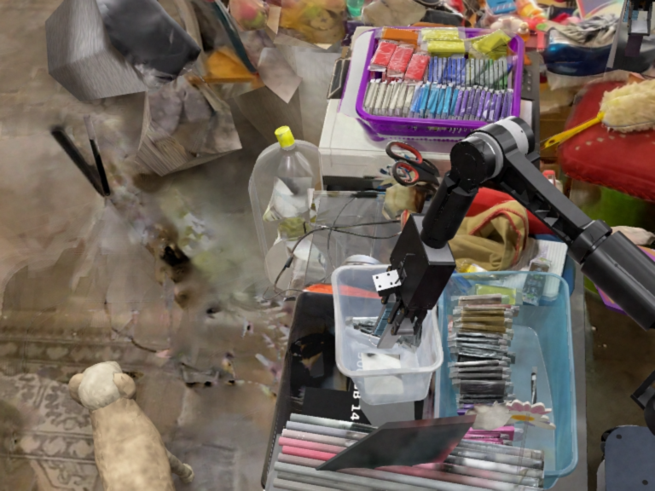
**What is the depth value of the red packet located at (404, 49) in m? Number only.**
1.92

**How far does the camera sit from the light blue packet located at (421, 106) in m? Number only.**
1.83

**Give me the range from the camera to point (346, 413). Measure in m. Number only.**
1.58

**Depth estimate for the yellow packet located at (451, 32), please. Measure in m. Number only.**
1.95

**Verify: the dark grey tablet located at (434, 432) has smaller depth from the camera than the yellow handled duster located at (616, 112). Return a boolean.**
true

